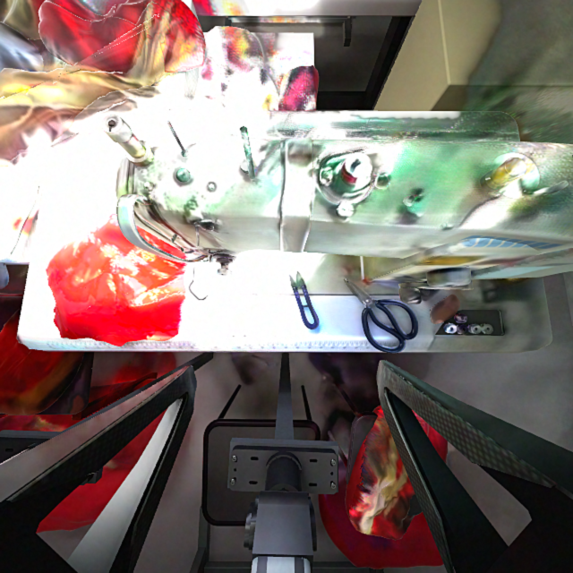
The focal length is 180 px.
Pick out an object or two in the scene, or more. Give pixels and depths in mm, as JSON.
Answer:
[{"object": "red fabric", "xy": [93, 287], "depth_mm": 368}, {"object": "sewing machine", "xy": [437, 209], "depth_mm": 162}]

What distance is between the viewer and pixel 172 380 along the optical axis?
3.10 inches

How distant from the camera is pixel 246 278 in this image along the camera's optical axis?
0.39 m

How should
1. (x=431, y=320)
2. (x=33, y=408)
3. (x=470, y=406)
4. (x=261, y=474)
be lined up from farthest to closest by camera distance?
(x=33, y=408) → (x=431, y=320) → (x=261, y=474) → (x=470, y=406)

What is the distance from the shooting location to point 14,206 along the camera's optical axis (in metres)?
0.38

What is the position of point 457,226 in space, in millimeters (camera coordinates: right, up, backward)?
(161, 56, -169)

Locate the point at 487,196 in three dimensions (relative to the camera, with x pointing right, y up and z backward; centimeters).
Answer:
(18.4, 8.2, -16.4)

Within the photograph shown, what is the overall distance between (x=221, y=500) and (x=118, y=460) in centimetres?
52.3

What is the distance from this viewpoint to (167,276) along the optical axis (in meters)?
0.38

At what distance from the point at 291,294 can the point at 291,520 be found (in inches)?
12.52

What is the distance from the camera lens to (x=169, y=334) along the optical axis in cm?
37.4

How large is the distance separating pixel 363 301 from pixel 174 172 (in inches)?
14.59

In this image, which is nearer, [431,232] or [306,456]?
[431,232]

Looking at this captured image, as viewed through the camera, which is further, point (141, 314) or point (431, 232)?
point (141, 314)

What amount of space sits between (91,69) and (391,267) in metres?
0.77

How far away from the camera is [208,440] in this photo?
2.247ft

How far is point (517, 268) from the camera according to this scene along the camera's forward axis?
0.791ft

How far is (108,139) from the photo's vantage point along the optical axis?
16.55 inches
